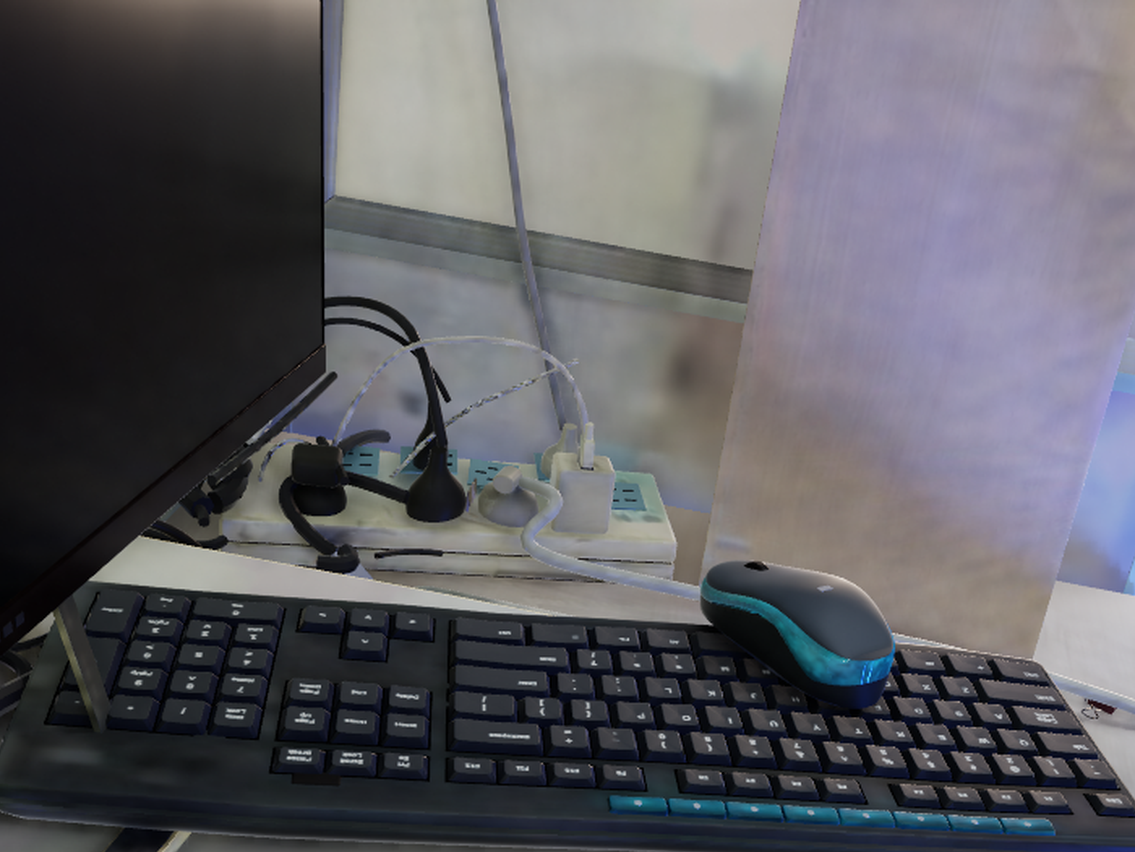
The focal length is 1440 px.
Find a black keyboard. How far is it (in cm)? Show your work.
Position in the image: (453, 745)
Edges: (19, 697), (1118, 776)
Apparent size = sqrt((1118 - 19)^2 + (776 - 697)^2) = 1102 px
Physical size: about 44.5 cm
Depth = focal length * physical size / apparent size = 1440 * 44.5 / 1102 = 58.1 cm
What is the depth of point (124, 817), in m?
0.505
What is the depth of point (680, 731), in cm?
59.9
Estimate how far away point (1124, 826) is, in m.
0.598
